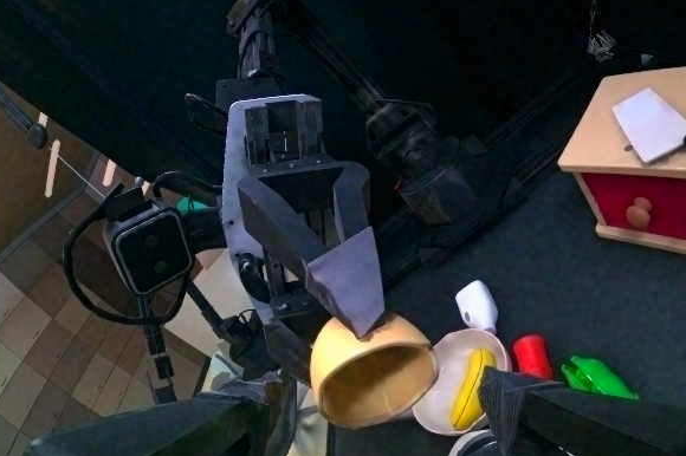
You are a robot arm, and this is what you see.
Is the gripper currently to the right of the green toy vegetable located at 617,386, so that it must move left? no
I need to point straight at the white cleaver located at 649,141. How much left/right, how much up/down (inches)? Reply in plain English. Go 8.7 inches to the right and 3.8 inches up.
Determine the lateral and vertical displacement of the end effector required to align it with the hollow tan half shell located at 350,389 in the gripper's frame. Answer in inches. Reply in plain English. Move 0.4 inches to the left and 0.6 inches down.
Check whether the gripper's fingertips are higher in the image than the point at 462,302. No.
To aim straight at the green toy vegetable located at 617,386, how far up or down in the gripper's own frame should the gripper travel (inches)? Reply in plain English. Just 3.5 inches down.
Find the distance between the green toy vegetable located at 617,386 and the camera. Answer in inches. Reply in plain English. Its depth is about 8.6 inches.
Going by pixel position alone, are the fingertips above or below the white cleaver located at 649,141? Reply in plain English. In the photo, the fingertips are below the white cleaver located at 649,141.
